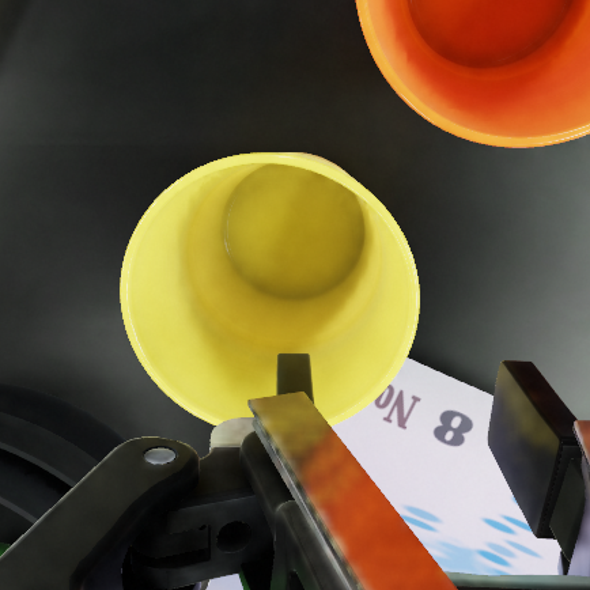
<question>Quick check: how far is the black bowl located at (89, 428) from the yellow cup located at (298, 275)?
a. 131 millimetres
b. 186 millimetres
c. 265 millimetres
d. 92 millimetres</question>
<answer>d. 92 millimetres</answer>
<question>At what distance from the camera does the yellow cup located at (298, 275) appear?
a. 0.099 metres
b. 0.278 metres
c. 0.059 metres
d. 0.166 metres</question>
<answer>b. 0.278 metres</answer>
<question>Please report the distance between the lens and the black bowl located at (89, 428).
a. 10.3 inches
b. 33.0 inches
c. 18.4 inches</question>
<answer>a. 10.3 inches</answer>
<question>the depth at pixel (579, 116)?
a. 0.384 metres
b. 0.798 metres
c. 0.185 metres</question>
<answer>c. 0.185 metres</answer>
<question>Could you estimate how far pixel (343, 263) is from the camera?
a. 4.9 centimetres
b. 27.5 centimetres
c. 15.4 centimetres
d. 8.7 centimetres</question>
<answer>b. 27.5 centimetres</answer>
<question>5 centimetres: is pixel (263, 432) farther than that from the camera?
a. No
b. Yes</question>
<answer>b. Yes</answer>
